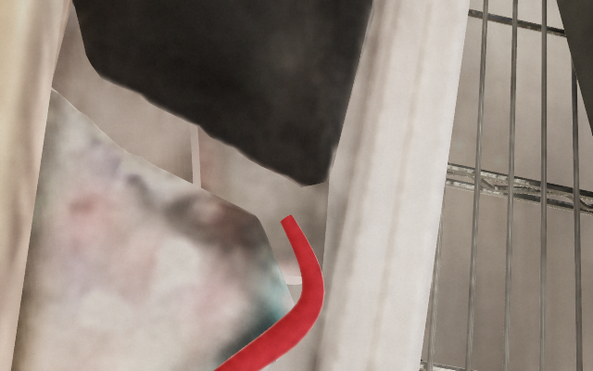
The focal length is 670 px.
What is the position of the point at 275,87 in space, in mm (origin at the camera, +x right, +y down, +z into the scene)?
(-3, -13, 85)

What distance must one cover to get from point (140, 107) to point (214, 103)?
10.9 cm

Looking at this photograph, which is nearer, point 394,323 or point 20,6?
point 20,6

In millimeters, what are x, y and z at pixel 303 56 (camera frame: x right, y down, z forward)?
(1, -17, 86)

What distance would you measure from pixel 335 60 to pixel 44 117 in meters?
0.039

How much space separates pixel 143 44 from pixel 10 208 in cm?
2.7

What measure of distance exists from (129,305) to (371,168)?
10.5 cm

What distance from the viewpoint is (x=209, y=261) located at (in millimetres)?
94

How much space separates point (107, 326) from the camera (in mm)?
88

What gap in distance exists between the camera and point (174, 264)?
9.3 cm

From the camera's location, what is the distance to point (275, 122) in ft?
0.282

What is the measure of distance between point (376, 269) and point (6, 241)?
11.1 centimetres

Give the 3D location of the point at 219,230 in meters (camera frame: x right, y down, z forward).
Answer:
(-0.011, 0.007, 0.097)

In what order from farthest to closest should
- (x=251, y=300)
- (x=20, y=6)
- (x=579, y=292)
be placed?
(x=579, y=292), (x=251, y=300), (x=20, y=6)

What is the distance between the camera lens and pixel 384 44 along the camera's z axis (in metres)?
0.202

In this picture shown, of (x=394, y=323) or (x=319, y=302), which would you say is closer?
(x=319, y=302)

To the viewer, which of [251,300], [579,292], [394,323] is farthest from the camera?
[579,292]

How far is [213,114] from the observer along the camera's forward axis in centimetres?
8.8

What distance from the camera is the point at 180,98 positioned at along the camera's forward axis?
0.089 metres

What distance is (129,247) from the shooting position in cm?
9.3

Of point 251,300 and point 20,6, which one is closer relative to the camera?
point 20,6

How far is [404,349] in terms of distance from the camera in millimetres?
165

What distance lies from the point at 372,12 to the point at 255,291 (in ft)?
0.144
